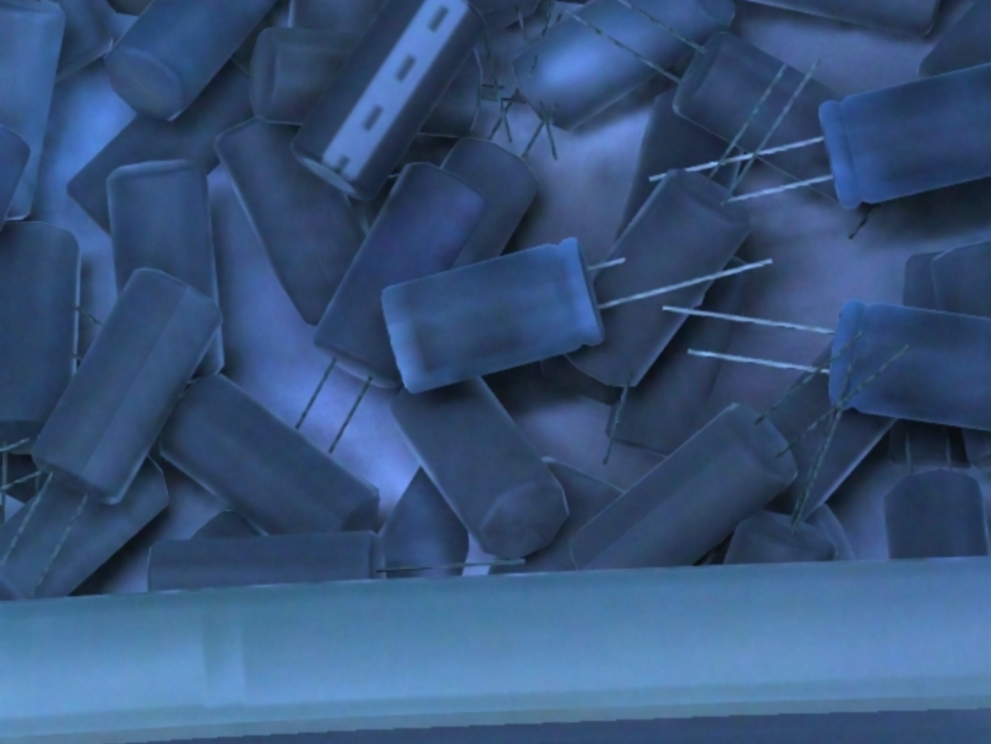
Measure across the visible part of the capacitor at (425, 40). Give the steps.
Real size ≈ 1.2 cm
Edges: (379, 9), (462, 65)
Size in pixels = √((462 - 379)² + (65 - 9)²) = 100 px
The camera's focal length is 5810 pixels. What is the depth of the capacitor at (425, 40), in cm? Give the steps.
Depth = focal length · real size / size in pixels = 5810 · 1.2 / 100 = 69.7 cm
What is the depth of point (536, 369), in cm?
72.6
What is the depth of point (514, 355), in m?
0.704
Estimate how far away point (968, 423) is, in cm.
69.7
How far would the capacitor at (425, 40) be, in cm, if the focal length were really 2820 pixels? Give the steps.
Depth = focal length · real size / size in pixels = 2820 · 1.2 / 100 = 33.8 cm
